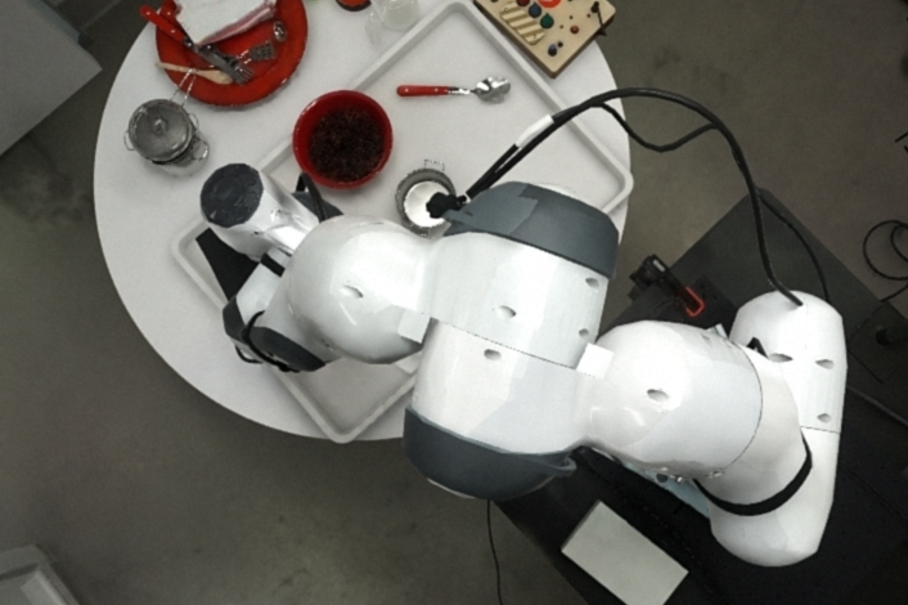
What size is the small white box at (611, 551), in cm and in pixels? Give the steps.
True size: about 15.4 cm
Edges: (577, 524), (668, 596)
Size in pixels = sqrt((668 - 577)^2 + (596 - 524)^2) = 116 px
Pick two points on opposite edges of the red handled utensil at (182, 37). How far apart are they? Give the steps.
True size: about 20.5 cm
Edges: (140, 7), (242, 80)
Size in pixels = sqrt((242 - 140)^2 + (80 - 7)^2) = 125 px
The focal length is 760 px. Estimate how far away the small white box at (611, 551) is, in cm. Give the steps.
Depth = focal length * true size / size in pixels = 760 * 15.4 / 116 = 100.9 cm
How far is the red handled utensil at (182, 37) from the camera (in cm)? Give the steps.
Depth = focal length * true size / size in pixels = 760 * 20.5 / 125 = 124.6 cm
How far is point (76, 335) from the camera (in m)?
2.034
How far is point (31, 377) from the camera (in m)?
2.029
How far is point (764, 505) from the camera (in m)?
0.634
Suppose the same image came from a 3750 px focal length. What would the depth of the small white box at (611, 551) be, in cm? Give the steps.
Depth = focal length * true size / size in pixels = 3750 * 15.4 / 116 = 497.8 cm
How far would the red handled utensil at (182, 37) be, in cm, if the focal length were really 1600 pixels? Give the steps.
Depth = focal length * true size / size in pixels = 1600 * 20.5 / 125 = 262.4 cm
